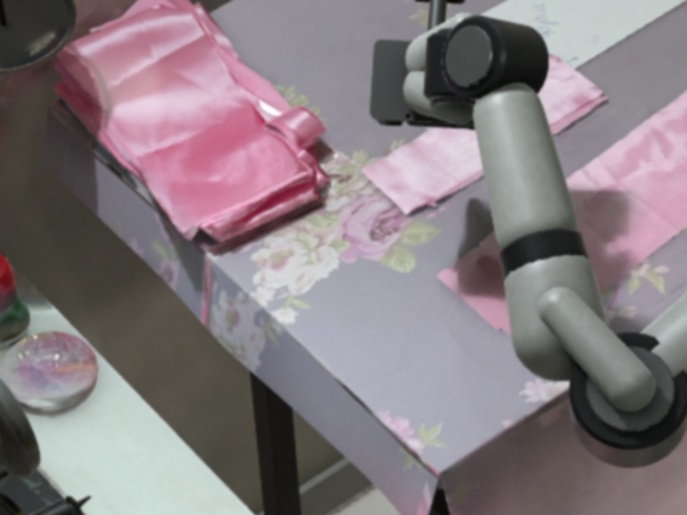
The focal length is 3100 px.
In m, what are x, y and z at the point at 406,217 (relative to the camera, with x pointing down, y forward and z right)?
(-0.035, 2.673, 0.054)

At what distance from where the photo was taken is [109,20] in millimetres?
2894

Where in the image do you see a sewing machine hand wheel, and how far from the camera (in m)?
(2, 420), 2.487 m

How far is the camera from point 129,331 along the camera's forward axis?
10.500ft

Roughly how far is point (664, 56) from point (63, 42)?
1.797 ft

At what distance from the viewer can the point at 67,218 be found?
3027mm

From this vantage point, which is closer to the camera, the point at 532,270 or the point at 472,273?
the point at 532,270

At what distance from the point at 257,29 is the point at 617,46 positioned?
0.33 m

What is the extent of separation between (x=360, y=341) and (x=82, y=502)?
10.76 inches

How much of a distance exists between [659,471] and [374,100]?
1.458 feet

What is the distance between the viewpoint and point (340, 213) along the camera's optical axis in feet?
8.79

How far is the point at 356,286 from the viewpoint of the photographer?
2623mm

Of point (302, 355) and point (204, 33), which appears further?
point (204, 33)

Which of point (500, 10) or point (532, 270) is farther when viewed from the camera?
point (500, 10)

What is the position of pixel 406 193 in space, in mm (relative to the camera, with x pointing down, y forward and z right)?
(-56, 2687, 55)

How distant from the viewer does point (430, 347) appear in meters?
2.57

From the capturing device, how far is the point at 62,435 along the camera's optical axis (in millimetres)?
2721

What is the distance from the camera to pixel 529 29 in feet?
7.71
